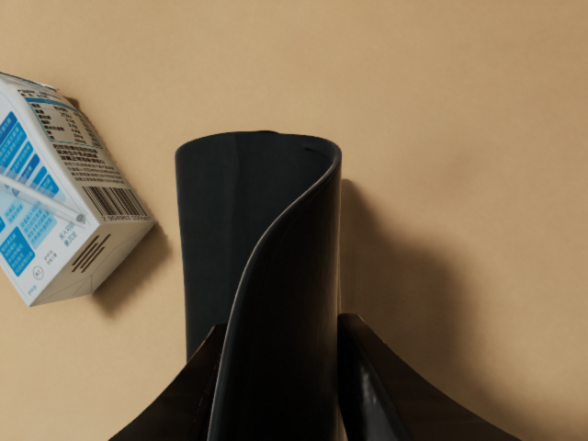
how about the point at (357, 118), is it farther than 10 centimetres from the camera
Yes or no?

Yes

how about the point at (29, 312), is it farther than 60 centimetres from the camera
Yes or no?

No

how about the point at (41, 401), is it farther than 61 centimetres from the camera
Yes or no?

No

